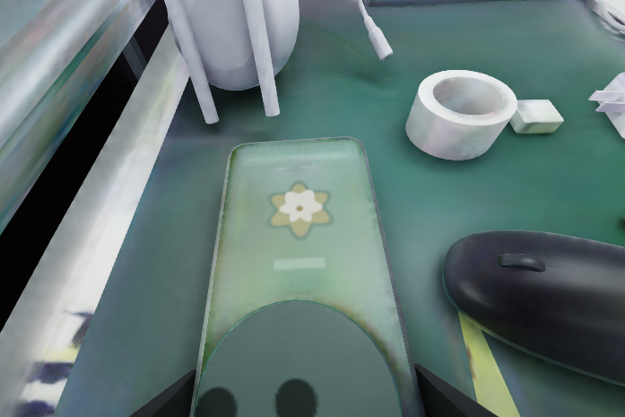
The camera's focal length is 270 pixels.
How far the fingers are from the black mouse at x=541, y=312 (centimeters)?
9.2 cm.
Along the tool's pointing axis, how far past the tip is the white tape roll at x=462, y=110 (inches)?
5.2 in.
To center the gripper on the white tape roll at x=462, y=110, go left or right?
Right.
